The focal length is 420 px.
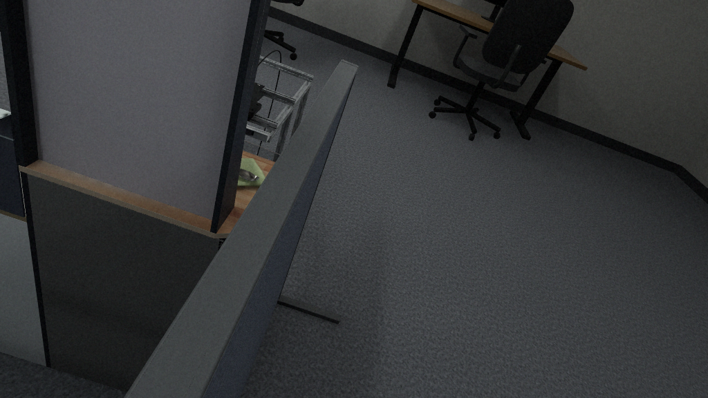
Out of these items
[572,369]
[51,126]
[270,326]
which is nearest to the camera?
[51,126]

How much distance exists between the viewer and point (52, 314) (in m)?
0.911

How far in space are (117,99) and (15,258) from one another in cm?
44.8

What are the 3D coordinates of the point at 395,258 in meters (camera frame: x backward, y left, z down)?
(-1.801, -0.177, 0.257)

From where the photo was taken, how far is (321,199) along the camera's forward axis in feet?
6.483

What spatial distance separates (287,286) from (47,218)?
2.742 feet

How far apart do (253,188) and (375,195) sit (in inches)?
52.58

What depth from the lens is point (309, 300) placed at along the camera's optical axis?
1.461m

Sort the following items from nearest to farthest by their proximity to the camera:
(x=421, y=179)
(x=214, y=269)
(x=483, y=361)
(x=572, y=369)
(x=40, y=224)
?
(x=214, y=269) → (x=40, y=224) → (x=483, y=361) → (x=572, y=369) → (x=421, y=179)

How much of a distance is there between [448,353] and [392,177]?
1.119 meters

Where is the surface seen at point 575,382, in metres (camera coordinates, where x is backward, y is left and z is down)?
(-1.566, -0.829, 0.686)

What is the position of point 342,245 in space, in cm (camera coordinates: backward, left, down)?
(-175.7, 4.8, 19.6)

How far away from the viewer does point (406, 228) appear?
2.013 metres

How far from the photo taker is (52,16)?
59.1 cm

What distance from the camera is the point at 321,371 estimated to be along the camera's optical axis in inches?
49.56

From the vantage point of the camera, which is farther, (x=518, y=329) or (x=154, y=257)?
(x=518, y=329)

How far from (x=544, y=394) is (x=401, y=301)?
23.01 inches

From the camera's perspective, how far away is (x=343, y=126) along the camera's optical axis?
271.5 cm

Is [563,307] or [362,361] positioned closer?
[362,361]

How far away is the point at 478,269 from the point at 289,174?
1607 mm

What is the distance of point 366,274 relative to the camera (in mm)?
1663

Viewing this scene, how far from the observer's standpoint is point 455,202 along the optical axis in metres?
2.388

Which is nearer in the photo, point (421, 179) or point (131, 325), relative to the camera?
point (131, 325)
